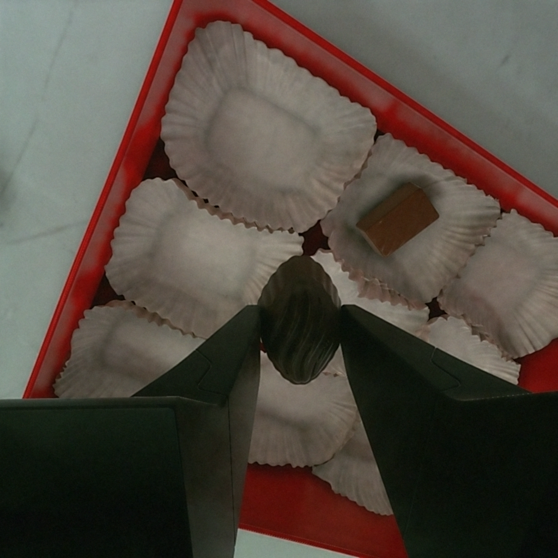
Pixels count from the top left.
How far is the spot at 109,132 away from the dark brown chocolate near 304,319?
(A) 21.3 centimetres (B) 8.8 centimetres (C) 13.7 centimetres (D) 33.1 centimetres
C
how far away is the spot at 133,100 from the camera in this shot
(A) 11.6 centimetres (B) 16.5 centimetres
B
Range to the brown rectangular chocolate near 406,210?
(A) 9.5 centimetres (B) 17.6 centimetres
B
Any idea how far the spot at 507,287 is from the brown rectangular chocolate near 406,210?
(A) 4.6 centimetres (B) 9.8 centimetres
B
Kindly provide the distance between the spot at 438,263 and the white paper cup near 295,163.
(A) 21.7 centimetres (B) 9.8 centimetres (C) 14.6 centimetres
B
